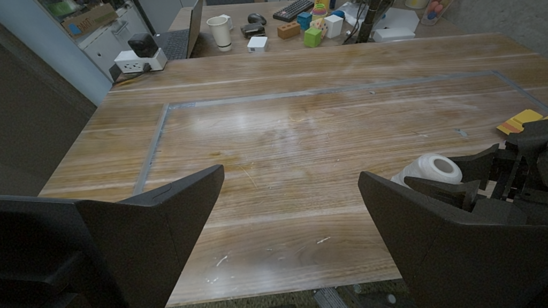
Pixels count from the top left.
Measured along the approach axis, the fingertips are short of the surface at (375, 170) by 9.6 inches.
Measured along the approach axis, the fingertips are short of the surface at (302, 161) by 10.2 inches.
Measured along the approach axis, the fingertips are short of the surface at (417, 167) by 4.8 inches.
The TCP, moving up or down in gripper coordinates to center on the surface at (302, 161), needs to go 4.5 inches down.
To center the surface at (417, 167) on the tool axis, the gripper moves 7.1 inches to the right and 2.1 inches down.
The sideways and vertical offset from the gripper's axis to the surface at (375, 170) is 7.9 inches to the right and 4.9 inches down.
